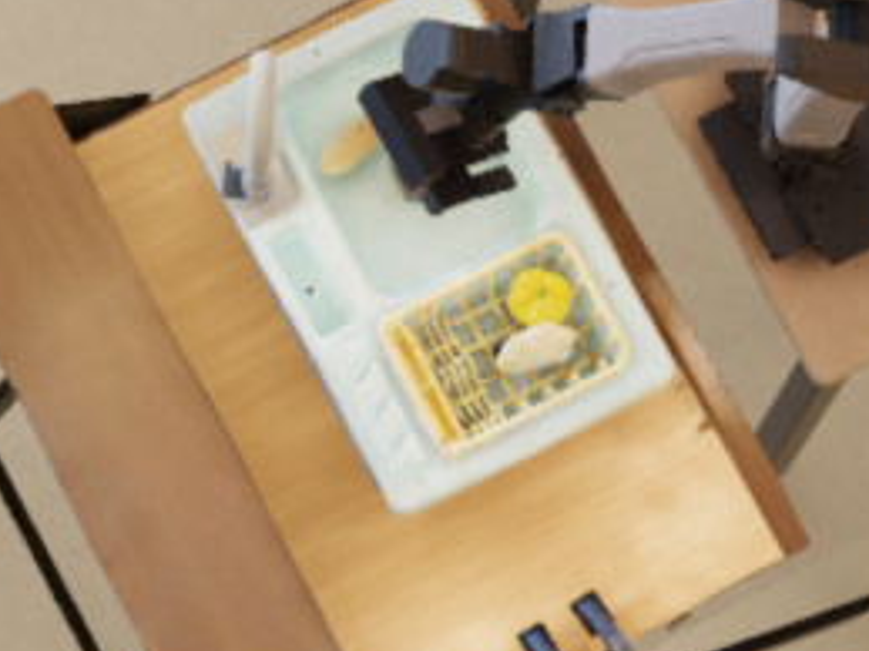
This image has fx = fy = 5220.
To fit around the yellow dish rack, the fingers should spread 18 centimeters.
In this image, the depth of the blue clamp located at (538, 639) is roughly 433 centimeters.
The depth of the yellow dish rack is 434 centimeters.
The yellow bell pepper lies at roughly 432 centimeters from the camera.
